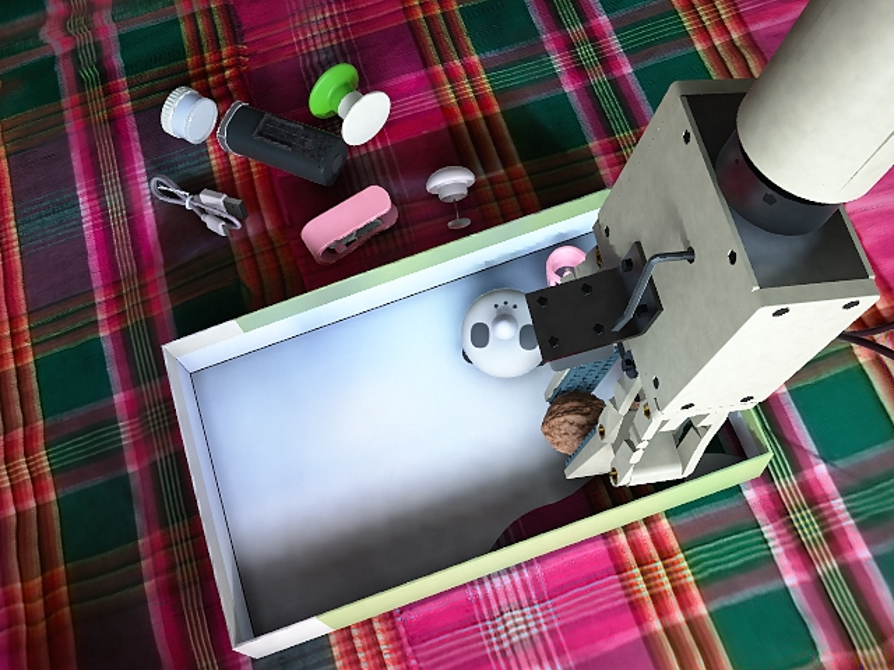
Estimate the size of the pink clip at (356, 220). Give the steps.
Actual size ≈ 5.0 cm
Edge pixels: (308, 249), (391, 200)
Size in pixels = √((391 - 308)² + (249 - 200)²) = 96 px
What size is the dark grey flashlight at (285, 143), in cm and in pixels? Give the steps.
Actual size ≈ 7.3 cm
Edge pixels: (220, 121), (343, 164)
Size in pixels = √((343 - 220)² + (164 - 121)²) = 130 px
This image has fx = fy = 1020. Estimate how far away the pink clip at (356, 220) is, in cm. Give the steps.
Depth = focal length × actual size / size in pixels = 1020 × 5.0 / 96 = 53.1 cm
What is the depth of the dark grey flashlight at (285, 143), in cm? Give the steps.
Depth = focal length × actual size / size in pixels = 1020 × 7.3 / 130 = 57.3 cm
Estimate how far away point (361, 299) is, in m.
0.518
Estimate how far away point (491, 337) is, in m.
0.495
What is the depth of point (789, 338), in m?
0.305
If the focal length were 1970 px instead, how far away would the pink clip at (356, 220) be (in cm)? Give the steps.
Depth = focal length × actual size / size in pixels = 1970 × 5.0 / 96 = 102.6 cm
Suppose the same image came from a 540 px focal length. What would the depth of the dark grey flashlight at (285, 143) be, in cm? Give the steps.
Depth = focal length × actual size / size in pixels = 540 × 7.3 / 130 = 30.3 cm
